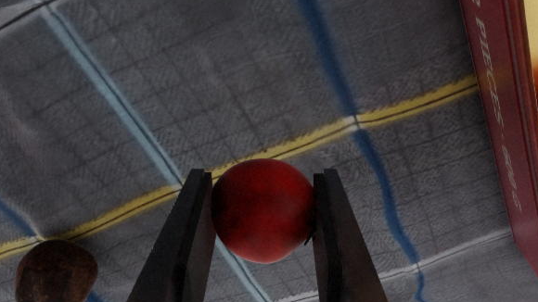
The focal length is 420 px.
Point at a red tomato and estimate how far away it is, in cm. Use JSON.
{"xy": [263, 190], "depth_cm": 11.4}
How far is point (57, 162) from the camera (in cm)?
21.6
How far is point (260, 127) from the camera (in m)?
0.21
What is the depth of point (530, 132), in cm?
14.7
